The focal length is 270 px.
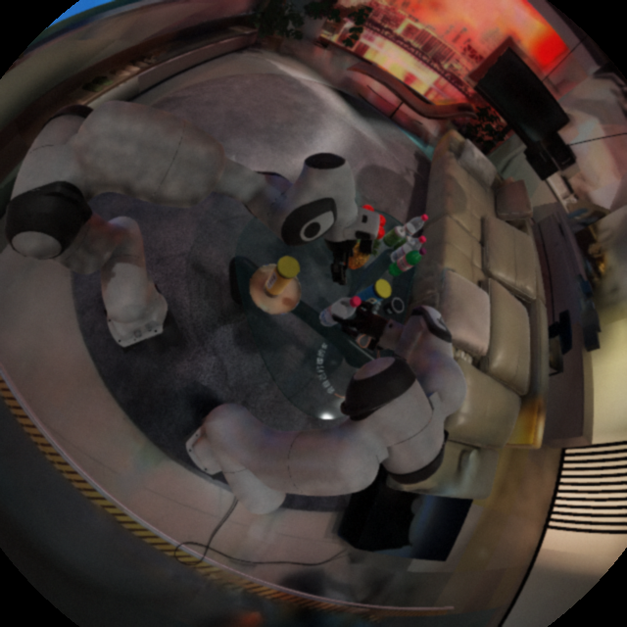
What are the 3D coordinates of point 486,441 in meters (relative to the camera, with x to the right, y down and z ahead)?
(0.864, 0.639, 1.049)

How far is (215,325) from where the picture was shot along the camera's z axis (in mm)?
1239

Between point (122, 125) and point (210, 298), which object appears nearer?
point (122, 125)

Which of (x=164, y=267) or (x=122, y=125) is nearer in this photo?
(x=122, y=125)

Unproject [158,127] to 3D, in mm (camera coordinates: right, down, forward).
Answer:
(-156, -187, 194)

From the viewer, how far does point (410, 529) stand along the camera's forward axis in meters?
1.040

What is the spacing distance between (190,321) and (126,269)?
78.3 cm

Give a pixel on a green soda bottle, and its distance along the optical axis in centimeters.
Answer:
(403, 266), 114.8 centimeters

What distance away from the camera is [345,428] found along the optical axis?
1.150 ft

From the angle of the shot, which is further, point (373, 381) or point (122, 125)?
point (373, 381)

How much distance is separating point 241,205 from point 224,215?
0.128m

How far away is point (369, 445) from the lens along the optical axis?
0.328 m

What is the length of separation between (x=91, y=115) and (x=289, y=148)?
76.50 inches

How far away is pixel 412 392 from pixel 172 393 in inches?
43.15

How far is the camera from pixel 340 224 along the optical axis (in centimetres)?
49.5

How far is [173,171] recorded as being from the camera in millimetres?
230

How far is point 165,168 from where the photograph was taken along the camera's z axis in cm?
22.0

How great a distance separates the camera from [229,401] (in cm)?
116.5

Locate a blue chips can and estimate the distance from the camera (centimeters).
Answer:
(384, 289), 93.9 centimeters

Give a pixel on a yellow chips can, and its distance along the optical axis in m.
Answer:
(272, 286), 0.886 m

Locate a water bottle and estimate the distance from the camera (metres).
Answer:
(346, 310), 0.816 metres
